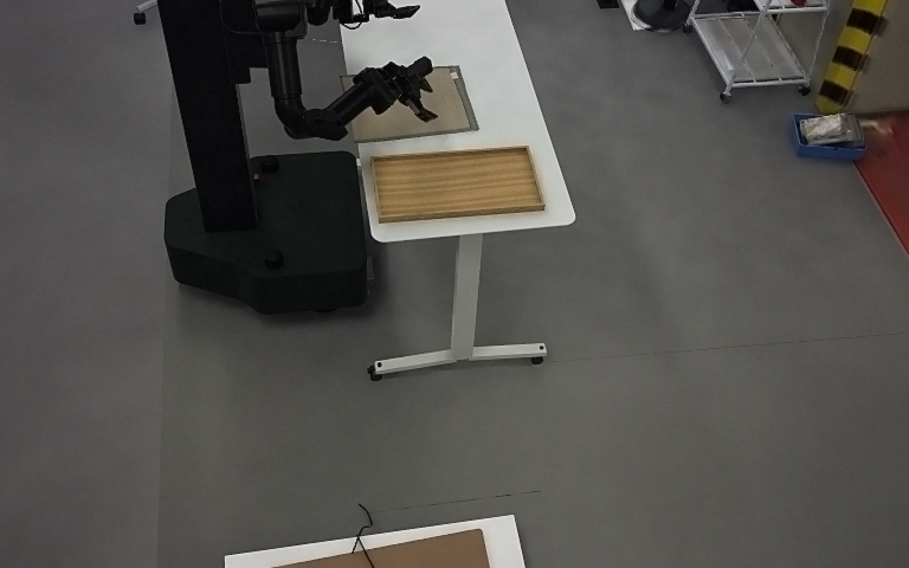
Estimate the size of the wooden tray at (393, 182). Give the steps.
True size ≈ 46.9 cm
Endpoints: (377, 188), (532, 176)
Size in pixels = √((532 − 377)² + (188 − 176)²) = 155 px
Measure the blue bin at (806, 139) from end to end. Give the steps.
True size ≈ 28.6 cm
Endpoints: (793, 138), (863, 135)
Size in pixels = √((863 − 793)² + (138 − 135)²) = 70 px
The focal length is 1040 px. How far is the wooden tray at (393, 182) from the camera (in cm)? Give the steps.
Depth = focal length × true size / size in pixels = 1040 × 46.9 / 155 = 314.7 cm
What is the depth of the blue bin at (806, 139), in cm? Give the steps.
Depth = focal length × true size / size in pixels = 1040 × 28.6 / 70 = 424.9 cm
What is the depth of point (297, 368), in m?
3.63
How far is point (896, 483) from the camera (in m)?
3.44
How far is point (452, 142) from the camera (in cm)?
326.0
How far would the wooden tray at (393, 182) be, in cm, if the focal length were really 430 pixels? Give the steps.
Depth = focal length × true size / size in pixels = 430 × 46.9 / 155 = 130.1 cm
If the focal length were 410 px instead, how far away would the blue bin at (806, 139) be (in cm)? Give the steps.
Depth = focal length × true size / size in pixels = 410 × 28.6 / 70 = 167.5 cm
